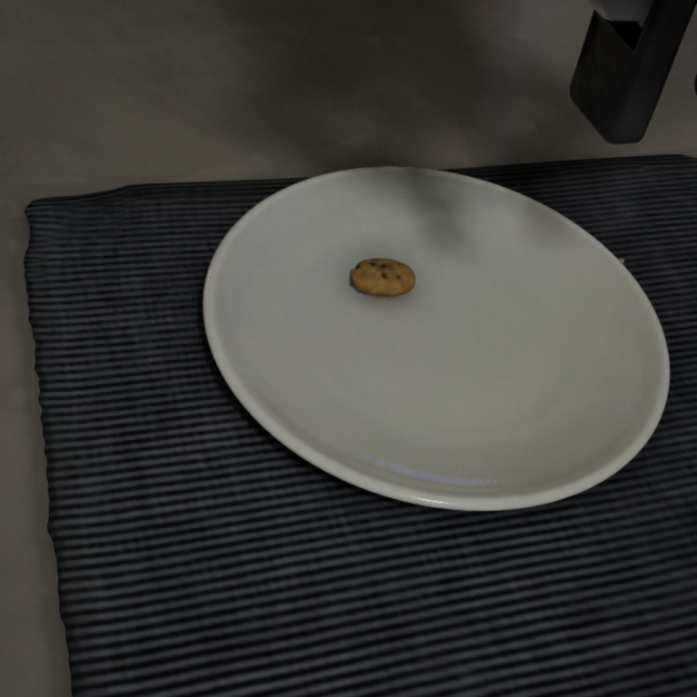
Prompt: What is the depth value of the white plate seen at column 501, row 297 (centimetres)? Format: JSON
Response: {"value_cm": 31.6}

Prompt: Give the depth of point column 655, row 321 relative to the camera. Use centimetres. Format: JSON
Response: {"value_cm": 30.5}

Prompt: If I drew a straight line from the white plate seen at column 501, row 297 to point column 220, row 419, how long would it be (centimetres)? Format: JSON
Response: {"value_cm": 10.0}

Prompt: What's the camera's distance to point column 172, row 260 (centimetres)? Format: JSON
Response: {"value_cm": 31.4}

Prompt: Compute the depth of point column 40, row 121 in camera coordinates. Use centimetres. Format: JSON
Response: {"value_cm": 35.6}

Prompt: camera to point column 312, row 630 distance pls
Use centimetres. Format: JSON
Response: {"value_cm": 23.5}

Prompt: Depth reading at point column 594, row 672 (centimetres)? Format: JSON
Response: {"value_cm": 23.8}

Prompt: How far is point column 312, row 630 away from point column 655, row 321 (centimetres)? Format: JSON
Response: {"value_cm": 14.5}

